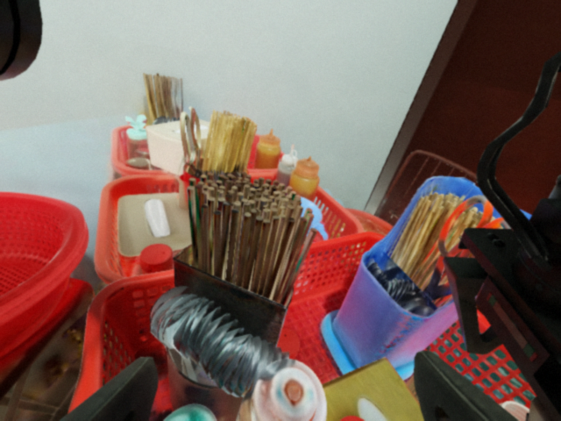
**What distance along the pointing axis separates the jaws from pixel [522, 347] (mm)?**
16 mm

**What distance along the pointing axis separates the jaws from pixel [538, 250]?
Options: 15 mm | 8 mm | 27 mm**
27 mm

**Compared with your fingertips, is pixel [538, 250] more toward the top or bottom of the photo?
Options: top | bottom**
top

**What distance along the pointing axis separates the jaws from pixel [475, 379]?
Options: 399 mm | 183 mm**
183 mm

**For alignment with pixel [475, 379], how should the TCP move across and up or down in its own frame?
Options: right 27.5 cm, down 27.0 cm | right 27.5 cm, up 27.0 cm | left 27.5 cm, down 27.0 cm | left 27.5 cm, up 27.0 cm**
right 27.5 cm, down 27.0 cm

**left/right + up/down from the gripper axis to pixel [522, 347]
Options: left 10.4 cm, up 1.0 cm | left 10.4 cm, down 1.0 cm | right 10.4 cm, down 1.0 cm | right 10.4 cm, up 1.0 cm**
right 10.4 cm, down 1.0 cm

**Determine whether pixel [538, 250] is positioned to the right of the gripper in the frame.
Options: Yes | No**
Yes

